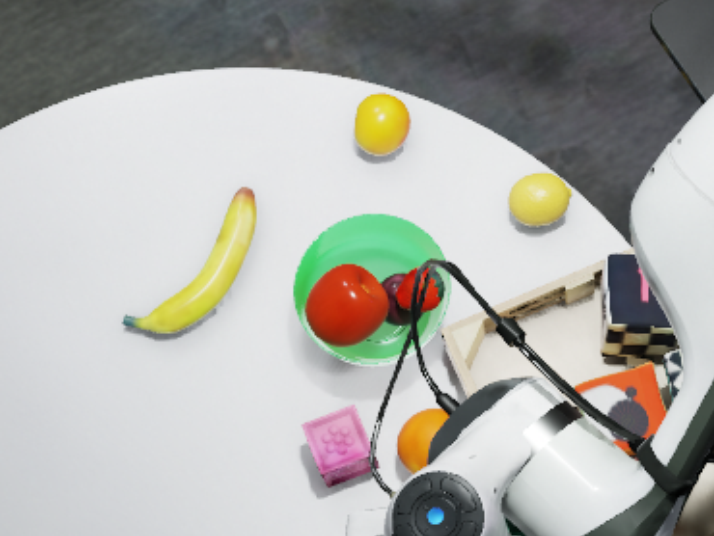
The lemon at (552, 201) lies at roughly 7.9 ft from the camera.
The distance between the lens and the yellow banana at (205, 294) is 8.0 ft.
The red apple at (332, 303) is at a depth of 7.7 ft.
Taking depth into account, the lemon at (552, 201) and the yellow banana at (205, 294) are 1.2 ft apart.
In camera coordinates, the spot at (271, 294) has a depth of 8.0 ft.
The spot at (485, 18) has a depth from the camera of 10.9 ft.
